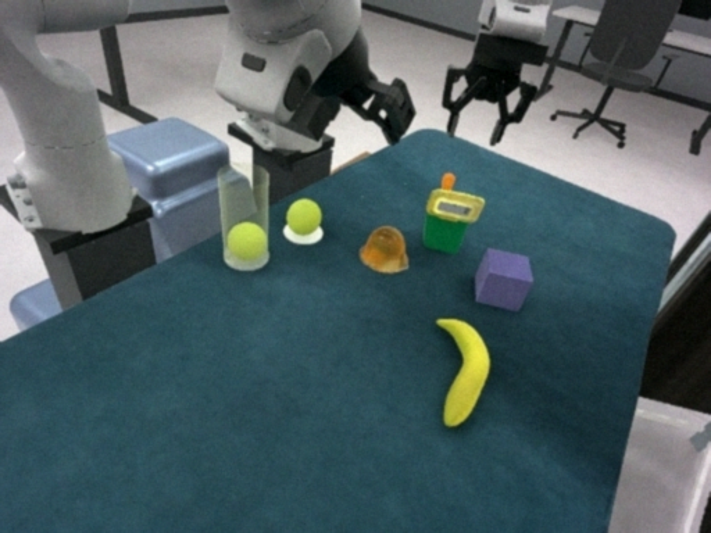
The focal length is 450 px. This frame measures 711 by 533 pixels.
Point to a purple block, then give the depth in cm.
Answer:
(506,290), 72.7 cm

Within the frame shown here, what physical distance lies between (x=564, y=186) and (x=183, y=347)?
99.6 centimetres

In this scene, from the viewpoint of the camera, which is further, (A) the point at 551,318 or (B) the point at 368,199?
(B) the point at 368,199

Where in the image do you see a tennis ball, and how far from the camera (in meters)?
[310,214], 0.782 meters

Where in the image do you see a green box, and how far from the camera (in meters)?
(445, 233), 0.825 meters

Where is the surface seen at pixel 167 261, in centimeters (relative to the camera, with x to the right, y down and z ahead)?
(-30.3, -0.8, 71.9)

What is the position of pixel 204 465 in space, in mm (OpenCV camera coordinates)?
(-163, 215, 482)

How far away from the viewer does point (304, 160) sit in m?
1.06

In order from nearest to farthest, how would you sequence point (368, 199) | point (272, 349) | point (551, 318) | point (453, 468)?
point (453, 468), point (272, 349), point (551, 318), point (368, 199)

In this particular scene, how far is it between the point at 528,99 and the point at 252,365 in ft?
1.83

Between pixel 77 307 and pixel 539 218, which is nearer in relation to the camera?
pixel 77 307

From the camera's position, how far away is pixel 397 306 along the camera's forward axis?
0.72 meters

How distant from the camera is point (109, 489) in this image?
45.1cm

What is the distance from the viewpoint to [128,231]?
769 mm

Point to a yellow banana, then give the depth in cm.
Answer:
[465, 336], 64.5 cm

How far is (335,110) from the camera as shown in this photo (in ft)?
1.69

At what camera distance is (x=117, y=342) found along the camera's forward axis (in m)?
0.59

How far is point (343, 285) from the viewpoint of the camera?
2.418 feet

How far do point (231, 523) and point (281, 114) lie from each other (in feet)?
1.28

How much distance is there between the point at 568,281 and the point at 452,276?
9.11 inches

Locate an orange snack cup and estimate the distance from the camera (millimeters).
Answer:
(385, 246), 762 millimeters

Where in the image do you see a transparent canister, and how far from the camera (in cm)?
[247, 190], 62.3 cm

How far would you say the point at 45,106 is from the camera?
59.9cm
